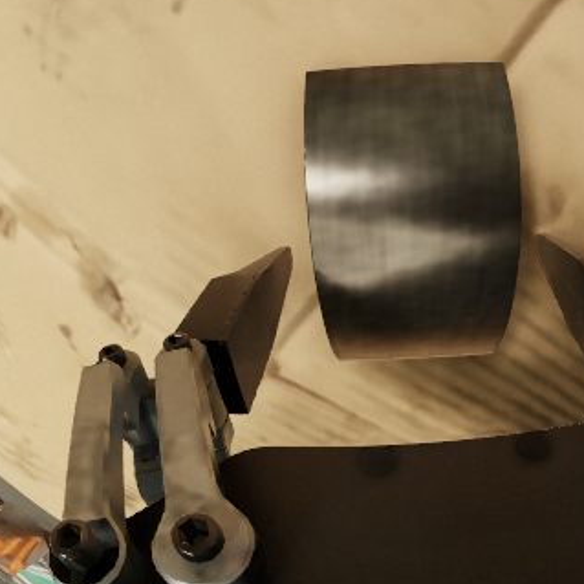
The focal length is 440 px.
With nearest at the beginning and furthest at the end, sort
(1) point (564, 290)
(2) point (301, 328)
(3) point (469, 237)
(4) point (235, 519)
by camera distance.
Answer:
(4) point (235, 519) < (1) point (564, 290) < (3) point (469, 237) < (2) point (301, 328)

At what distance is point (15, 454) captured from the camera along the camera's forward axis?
30.6 centimetres

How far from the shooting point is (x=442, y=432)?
0.197 meters

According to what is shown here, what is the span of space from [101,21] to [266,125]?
76 mm

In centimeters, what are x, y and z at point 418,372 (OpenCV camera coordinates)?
(5.2, 3.5, 18.0)

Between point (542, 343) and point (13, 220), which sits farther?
point (13, 220)

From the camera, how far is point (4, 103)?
15.6cm

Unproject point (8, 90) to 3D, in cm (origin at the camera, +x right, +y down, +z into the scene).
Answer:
(-12.7, -8.0, 15.2)

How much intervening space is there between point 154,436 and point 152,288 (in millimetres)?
110

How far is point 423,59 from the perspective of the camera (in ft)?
0.393

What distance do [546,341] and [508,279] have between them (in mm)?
58

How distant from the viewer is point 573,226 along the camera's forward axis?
0.136 m

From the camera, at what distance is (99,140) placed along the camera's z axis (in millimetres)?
155

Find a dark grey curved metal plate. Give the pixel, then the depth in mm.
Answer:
[396,249], 128 mm

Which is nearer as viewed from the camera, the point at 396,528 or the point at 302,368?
the point at 396,528

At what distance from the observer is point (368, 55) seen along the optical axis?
12.3cm

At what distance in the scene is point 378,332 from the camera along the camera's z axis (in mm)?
150

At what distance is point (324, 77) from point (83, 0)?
0.099 meters
